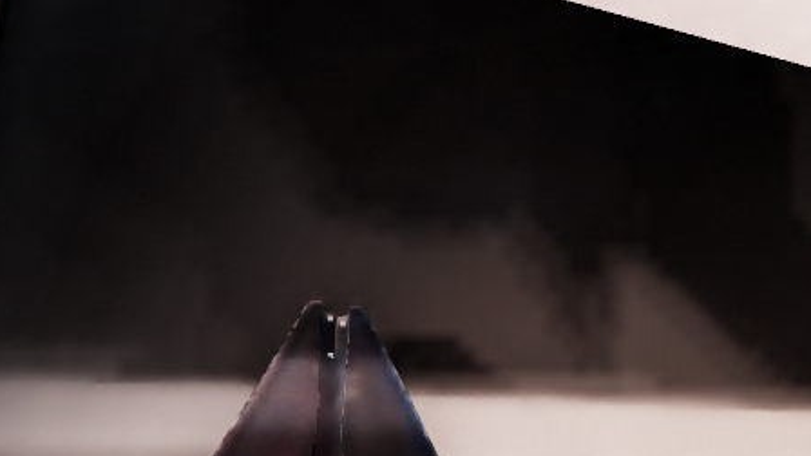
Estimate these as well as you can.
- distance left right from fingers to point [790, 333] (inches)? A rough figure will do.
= right by 2
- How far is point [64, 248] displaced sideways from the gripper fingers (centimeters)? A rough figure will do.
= left by 3
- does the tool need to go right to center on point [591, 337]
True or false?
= True.
